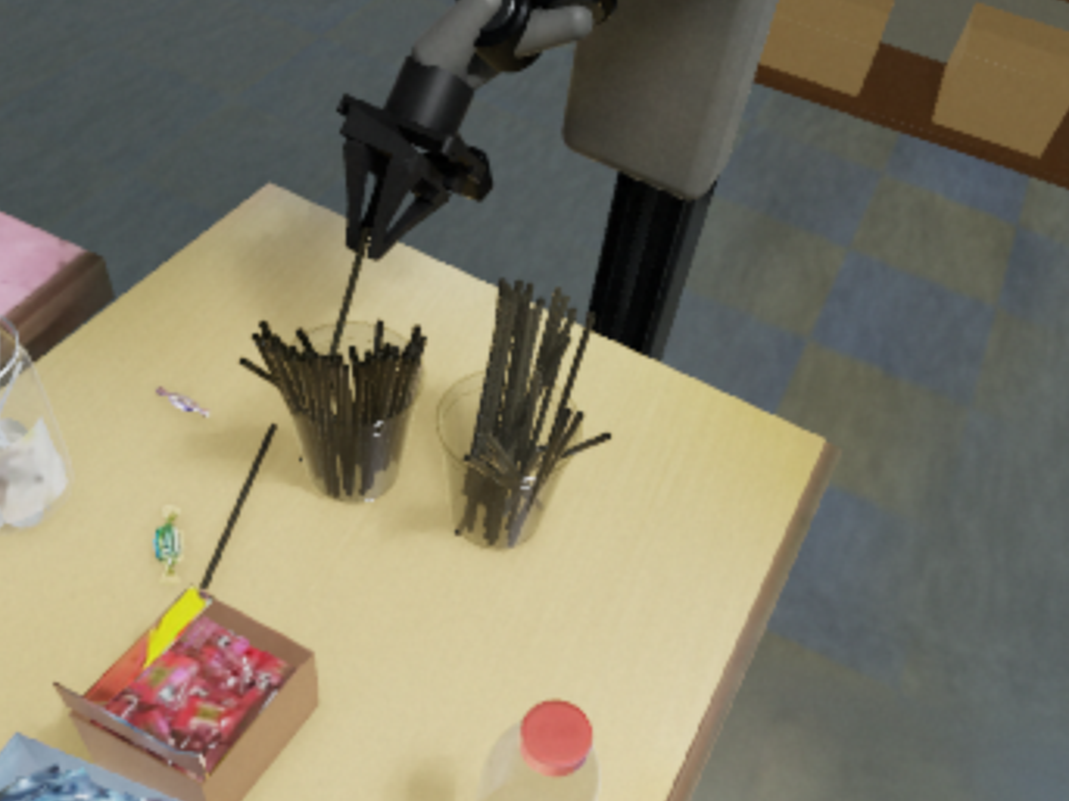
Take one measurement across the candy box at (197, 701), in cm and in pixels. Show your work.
Actual span ≈ 12.1 cm
Edges: (130, 648), (273, 762)
Span in pixels = √((273 - 130)² + (762 - 648)²) = 183 px
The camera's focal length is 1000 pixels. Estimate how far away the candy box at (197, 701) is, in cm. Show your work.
Distance = focal length × actual span / span in pixels = 1000 × 12.1 / 183 = 66.1 cm
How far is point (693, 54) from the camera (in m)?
0.916
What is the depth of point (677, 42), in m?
0.914
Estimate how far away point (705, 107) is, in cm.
94.6
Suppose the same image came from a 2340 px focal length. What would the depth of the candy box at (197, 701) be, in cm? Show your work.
Distance = focal length × actual span / span in pixels = 2340 × 12.1 / 183 = 154.7 cm
